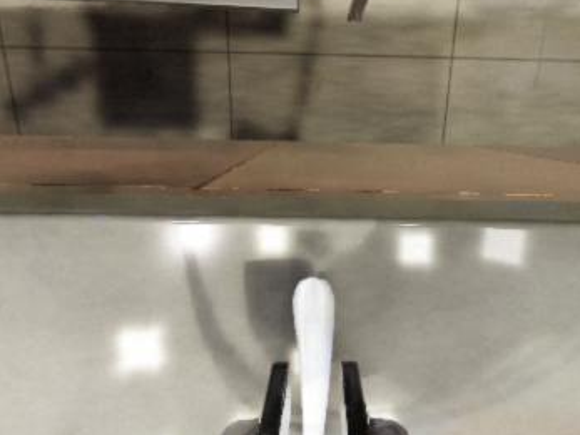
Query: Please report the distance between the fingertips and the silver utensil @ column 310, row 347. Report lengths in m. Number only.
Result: 0.013
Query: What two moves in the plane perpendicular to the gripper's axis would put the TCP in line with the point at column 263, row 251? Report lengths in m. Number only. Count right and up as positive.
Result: (-0.020, +0.052)
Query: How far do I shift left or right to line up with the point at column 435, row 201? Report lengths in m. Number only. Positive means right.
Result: +0.056
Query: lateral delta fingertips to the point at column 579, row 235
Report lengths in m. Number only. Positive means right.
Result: +0.102
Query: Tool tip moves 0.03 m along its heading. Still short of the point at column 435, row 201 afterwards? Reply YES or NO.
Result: YES
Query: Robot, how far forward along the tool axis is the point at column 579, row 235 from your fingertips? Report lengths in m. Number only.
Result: 0.008
